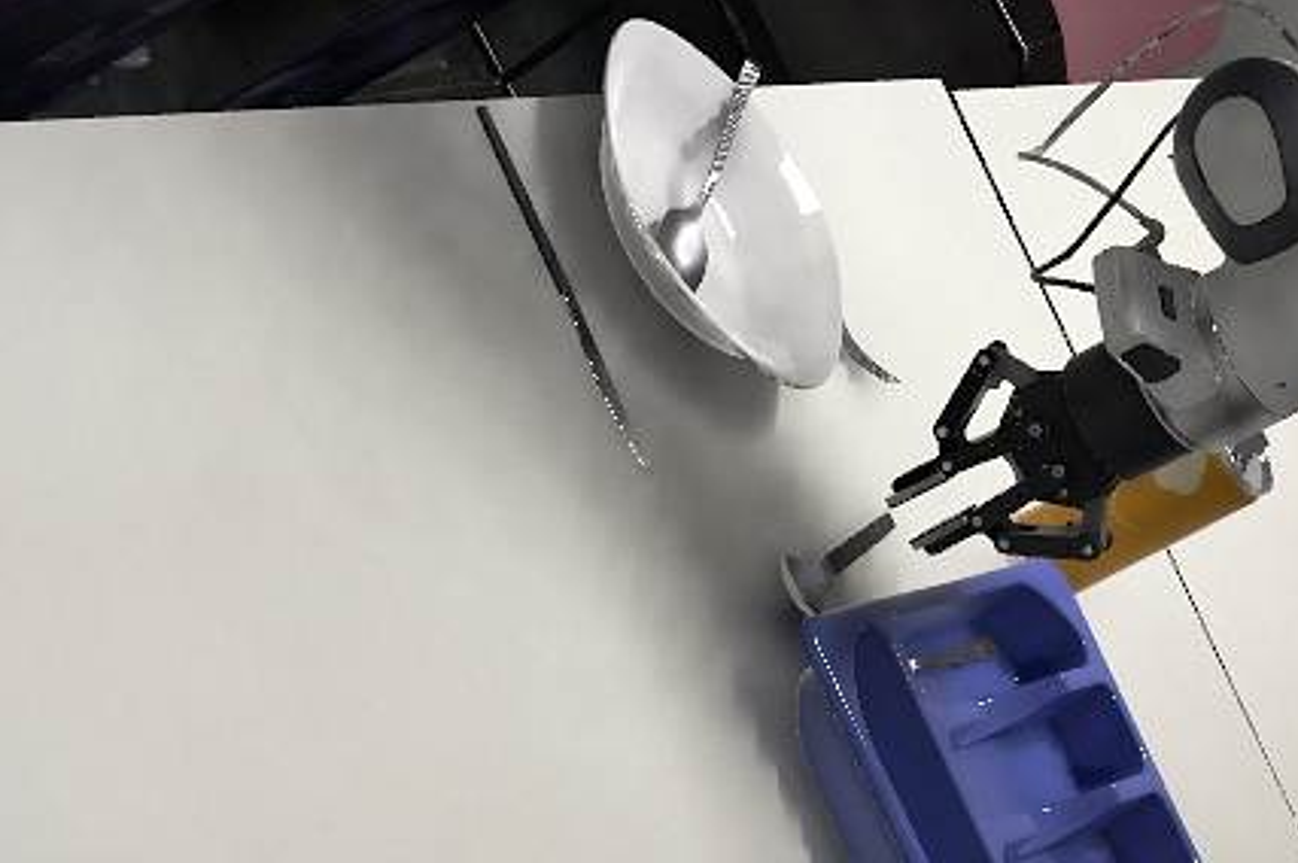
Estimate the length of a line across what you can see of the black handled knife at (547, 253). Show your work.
Actual size ≈ 21.4 cm
Endpoints: (482, 106), (644, 470)
Apparent size = sqrt((644 - 482)^2 + (470 - 106)^2) = 398 px
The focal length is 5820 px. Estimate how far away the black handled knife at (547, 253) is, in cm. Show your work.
Depth = focal length * actual size / apparent size = 5820 * 21.4 / 398 = 312.9 cm
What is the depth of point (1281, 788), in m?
3.58
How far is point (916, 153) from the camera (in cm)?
355.5
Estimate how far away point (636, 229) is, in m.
3.10
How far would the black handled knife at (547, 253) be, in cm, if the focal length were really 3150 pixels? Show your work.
Depth = focal length * actual size / apparent size = 3150 * 21.4 / 398 = 169.4 cm
